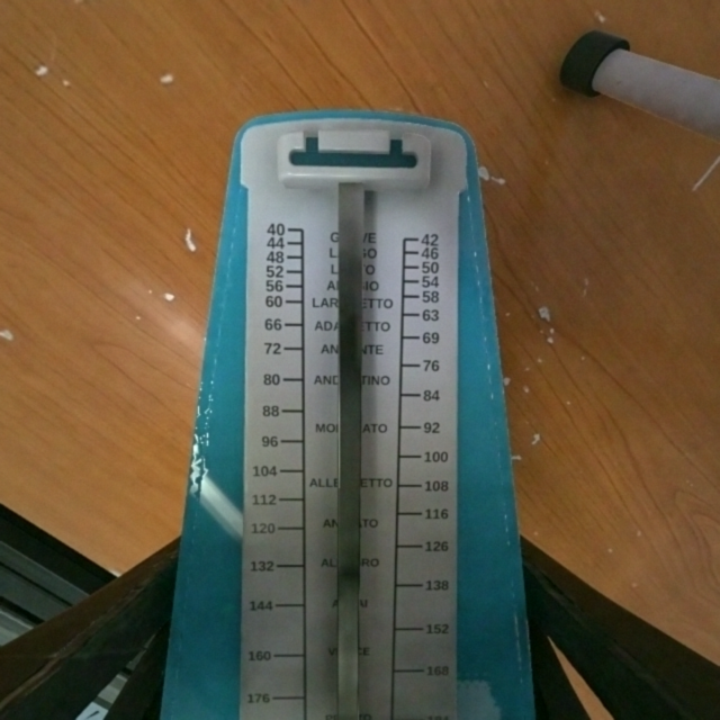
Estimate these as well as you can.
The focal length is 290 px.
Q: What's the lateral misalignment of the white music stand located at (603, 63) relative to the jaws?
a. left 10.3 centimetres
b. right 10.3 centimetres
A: b
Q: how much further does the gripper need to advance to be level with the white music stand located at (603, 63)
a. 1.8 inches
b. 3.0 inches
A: b
